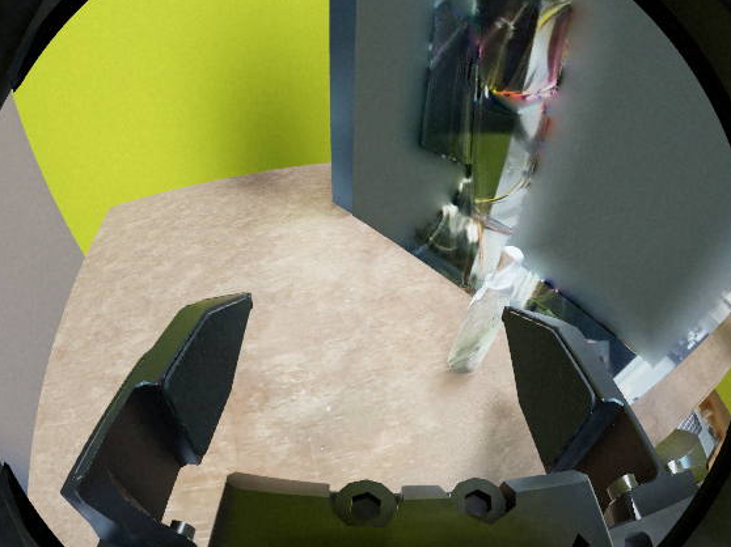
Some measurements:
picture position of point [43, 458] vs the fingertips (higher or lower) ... Lower.
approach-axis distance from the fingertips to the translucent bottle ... 9.6 cm.
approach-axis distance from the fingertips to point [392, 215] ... 28.0 cm.
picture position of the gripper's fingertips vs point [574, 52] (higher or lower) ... Lower.
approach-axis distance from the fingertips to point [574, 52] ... 12.2 cm.
